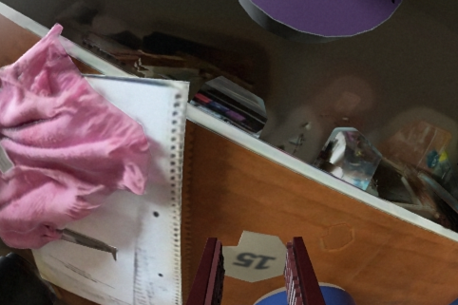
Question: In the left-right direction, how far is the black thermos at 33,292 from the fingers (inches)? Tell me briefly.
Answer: 12.2 in left or so.

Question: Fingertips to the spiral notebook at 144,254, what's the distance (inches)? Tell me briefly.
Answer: The gap is 6.3 in.

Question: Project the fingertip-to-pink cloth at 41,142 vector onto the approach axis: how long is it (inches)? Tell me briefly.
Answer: 2.4 in in the pointing direction.

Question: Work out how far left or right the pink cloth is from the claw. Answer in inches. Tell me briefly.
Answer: Something like 6.9 in left.

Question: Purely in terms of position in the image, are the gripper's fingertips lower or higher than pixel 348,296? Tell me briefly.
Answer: The gripper's fingertips are higher in the image.

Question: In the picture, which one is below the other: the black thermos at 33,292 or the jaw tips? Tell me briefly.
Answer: The black thermos at 33,292 appears below the jaw tips in the picture.

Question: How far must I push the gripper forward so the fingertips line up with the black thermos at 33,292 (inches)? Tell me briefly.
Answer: Roughly 2.0 in.

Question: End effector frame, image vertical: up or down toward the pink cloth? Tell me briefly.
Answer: I'd say up.

